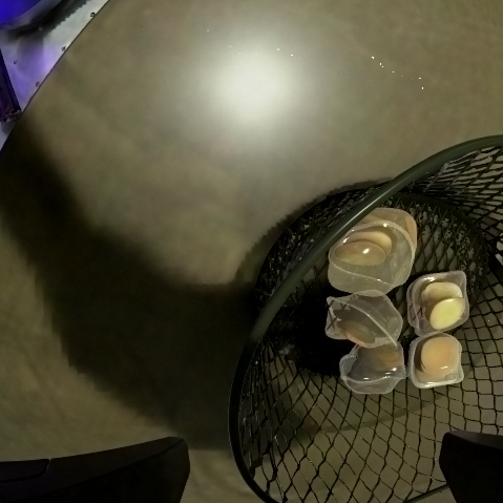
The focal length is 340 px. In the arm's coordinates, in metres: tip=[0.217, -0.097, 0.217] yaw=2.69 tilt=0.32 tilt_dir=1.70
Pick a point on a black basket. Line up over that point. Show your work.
Black basket: pixel (377, 196)
Where the gripper would land: (264, 271)
Error right in the image ≈ 0.017 m
Error up in the image ≈ 0.056 m
Image right, in the arm's axes = (cos(yaw), sin(yaw)) = (cos(2.69), sin(2.69)) = (-0.900, 0.436)
Image up, in the arm's axes = (-sin(yaw), cos(yaw)) = (-0.436, -0.900)
Move = error right * image right + error up * image up = 0.017 * (-0.900, 0.436) + 0.056 * (-0.436, -0.900) = (-0.040, -0.043) m
Goal = tip + move = (0.217, -0.097) + (-0.040, -0.043) = (0.177, -0.140) m
Distance to move = sqrt((-0.040)^2 + (-0.043)^2) = 0.059 m
Already lined up (within 0.02 m)? 0.059 >= 0.02, so no
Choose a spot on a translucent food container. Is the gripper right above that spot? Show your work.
Translucent food container: pixel (426, 353)
Where the gripper would land: (264, 271)
Error right in the image ≈ 0.096 m
Error up in the image ≈ -0.053 m
Image right, in the arm's axes = (cos(yaw), sin(yaw)) = (cos(2.69), sin(2.69)) = (-0.900, 0.436)
Image up, in the arm's axes = (-sin(yaw), cos(yaw)) = (-0.436, -0.900)
Move = error right * image right + error up * image up = 0.096 * (-0.900, 0.436) + (-0.053) * (-0.436, -0.900) = (-0.063, 0.090) m
Goal = tip + move = (0.217, -0.097) + (-0.063, 0.090) = (0.154, -0.007) m
Distance to move = sqrt((-0.063)^2 + 0.090^2) = 0.110 m
Lined up (within 0.02 m)? 0.110 >= 0.02, so no
